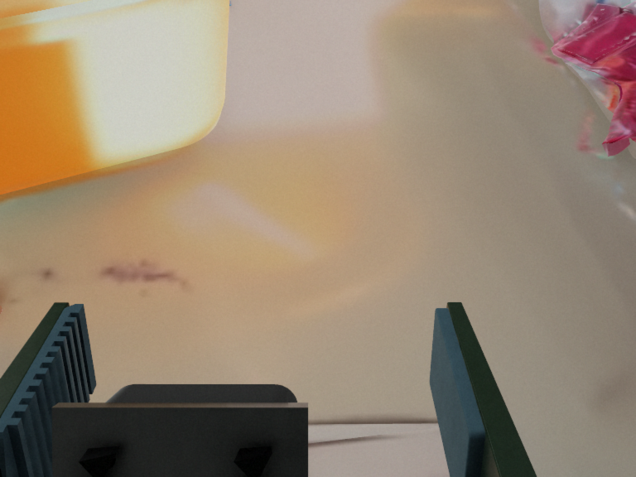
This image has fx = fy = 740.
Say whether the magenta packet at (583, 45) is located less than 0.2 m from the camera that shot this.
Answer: No
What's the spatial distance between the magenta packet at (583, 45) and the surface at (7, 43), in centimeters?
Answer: 33.4 cm
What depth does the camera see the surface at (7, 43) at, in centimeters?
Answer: 31.9 cm
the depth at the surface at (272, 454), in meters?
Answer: 0.079 m
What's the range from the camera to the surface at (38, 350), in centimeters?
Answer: 16.2 cm
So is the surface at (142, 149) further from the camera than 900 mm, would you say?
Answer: No
